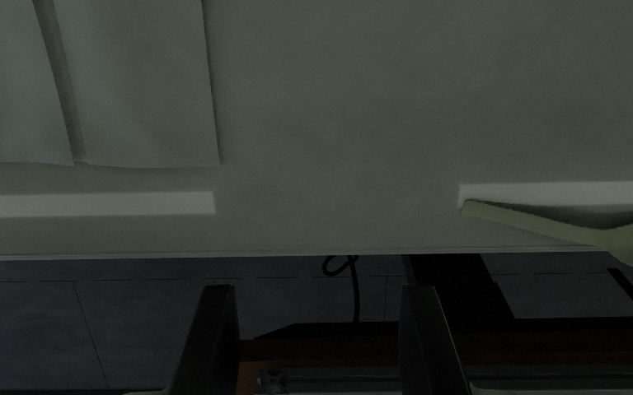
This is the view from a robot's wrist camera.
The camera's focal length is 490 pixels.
Note to self: check how much farther the plastic spoon seen at (x=608, y=237) is from the camera than point (x=49, y=47). Answer in cm.
Answer:
The gap is 4.6 centimeters.
how far away is point (x=109, y=336) from the camera in this shot
Answer in cm.
Answer:
Estimated at 155.0 centimeters.
Is point (x=627, y=349) less than 100 centimeters out from the lens? Return a boolean.
Answer:
true
